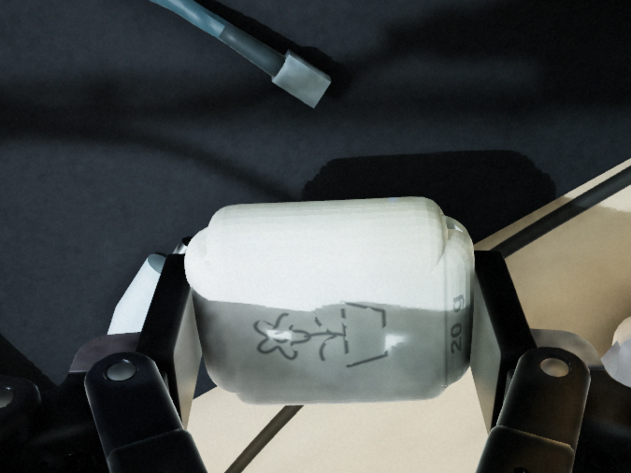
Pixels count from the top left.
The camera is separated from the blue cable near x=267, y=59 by 16.9 centimetres.
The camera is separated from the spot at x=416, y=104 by 18.6 centimetres.
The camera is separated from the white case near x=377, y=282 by 14.9 centimetres.
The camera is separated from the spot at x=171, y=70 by 18.2 centimetres.
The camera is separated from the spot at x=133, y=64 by 18.1 centimetres.
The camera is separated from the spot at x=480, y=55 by 18.0 centimetres.
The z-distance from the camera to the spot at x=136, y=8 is 17.4 centimetres.
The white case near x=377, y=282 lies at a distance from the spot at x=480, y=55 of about 6.6 centimetres.
